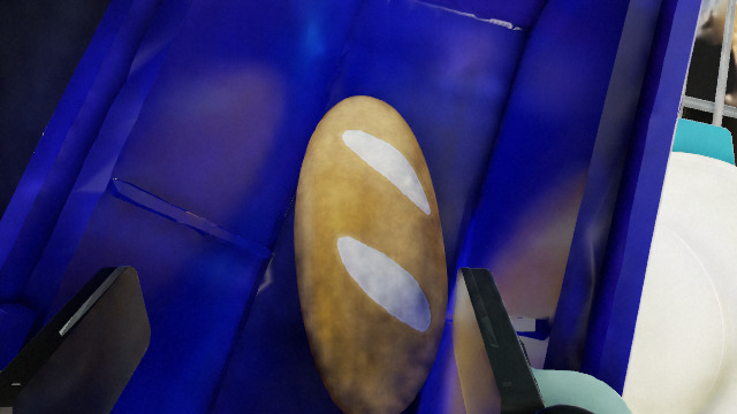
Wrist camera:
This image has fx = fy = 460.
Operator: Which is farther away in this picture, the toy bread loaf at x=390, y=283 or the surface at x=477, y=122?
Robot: Farther: the surface at x=477, y=122
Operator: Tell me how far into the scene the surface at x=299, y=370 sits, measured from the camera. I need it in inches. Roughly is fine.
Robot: Close to 9 inches.
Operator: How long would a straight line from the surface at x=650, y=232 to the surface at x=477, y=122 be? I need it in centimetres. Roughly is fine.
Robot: That's roughly 15 centimetres.
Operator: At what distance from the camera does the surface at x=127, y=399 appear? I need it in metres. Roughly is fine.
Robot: Close to 0.15 metres.
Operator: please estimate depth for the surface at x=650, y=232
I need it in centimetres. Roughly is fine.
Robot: It's about 10 centimetres away.
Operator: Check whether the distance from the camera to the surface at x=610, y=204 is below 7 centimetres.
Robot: no
